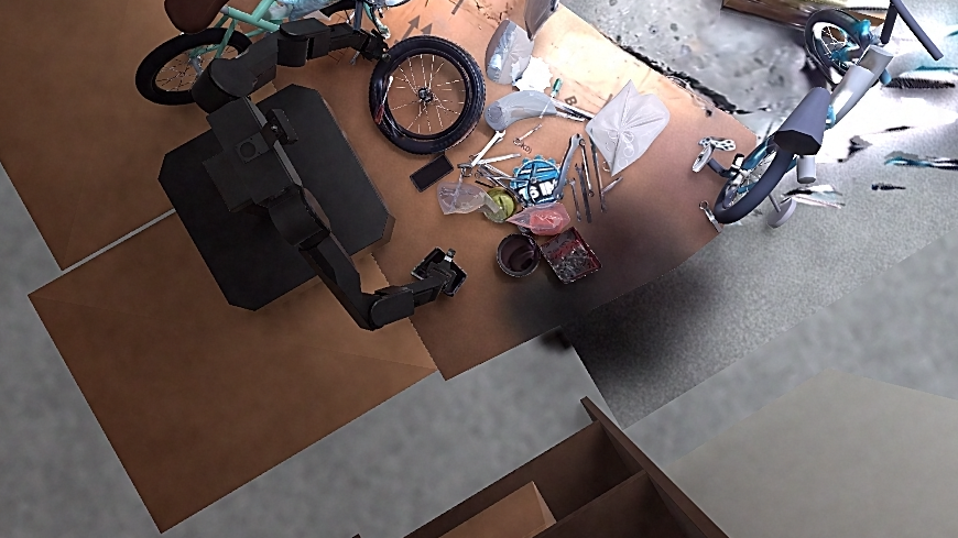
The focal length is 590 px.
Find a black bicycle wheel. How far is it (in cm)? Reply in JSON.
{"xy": [472, 112], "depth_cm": 216.7}
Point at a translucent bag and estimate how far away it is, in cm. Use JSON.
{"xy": [460, 198], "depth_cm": 219.3}
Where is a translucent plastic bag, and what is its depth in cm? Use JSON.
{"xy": [503, 110], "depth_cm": 215.5}
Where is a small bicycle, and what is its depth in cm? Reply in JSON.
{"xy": [791, 141], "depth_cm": 176.2}
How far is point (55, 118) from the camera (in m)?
2.218
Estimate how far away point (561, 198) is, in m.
2.247
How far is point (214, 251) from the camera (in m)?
1.960
